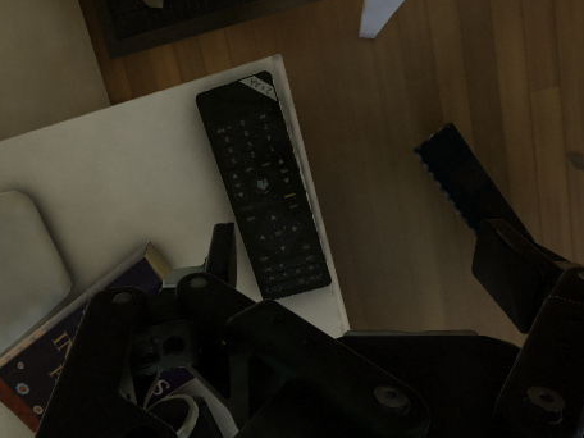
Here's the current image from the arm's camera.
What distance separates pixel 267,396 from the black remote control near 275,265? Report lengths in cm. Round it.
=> roughly 23 cm
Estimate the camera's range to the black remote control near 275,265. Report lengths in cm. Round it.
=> Around 33 cm.
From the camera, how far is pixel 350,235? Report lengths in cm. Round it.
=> Estimated at 101 cm.
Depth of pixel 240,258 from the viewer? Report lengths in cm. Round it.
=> It's about 36 cm away.
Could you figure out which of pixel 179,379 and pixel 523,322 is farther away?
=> Pixel 179,379 is the farther one.
